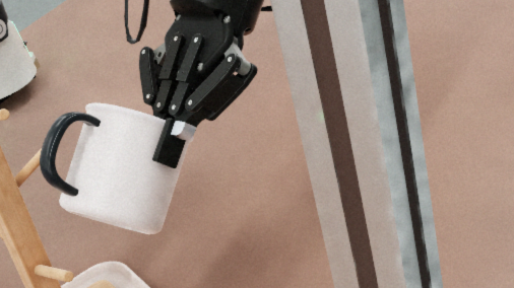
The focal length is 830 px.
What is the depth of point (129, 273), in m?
0.955
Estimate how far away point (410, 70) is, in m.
0.356
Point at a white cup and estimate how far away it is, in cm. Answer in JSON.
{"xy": [103, 158], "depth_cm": 65.8}
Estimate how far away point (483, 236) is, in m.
0.909
